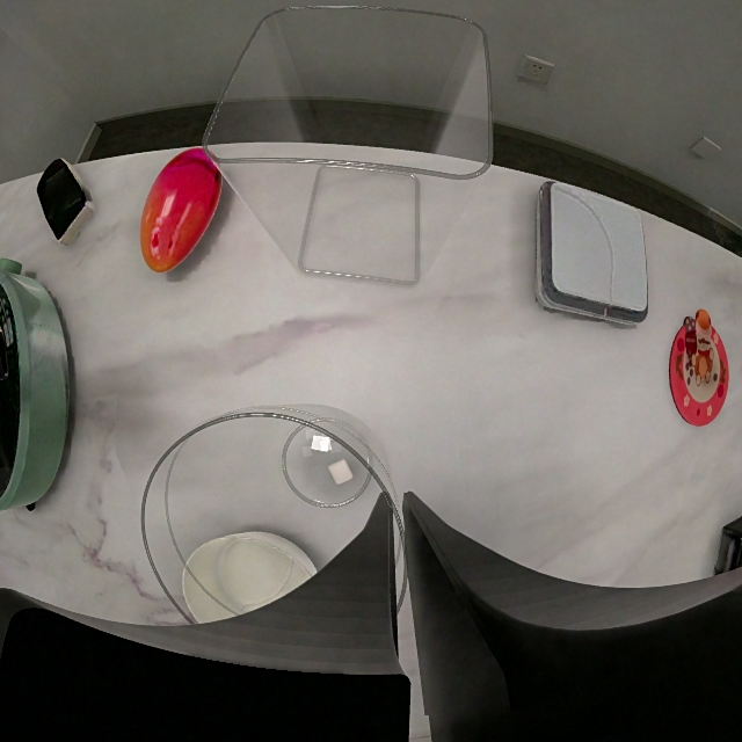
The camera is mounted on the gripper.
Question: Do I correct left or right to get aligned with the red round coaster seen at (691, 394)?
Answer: right

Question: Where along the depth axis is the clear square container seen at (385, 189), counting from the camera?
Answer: 13.5 cm

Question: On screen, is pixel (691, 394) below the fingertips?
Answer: no

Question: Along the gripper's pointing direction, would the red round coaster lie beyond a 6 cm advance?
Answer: yes

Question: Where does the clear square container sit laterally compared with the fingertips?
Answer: left by 0.2 cm

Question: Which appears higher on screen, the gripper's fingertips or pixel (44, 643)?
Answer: the gripper's fingertips

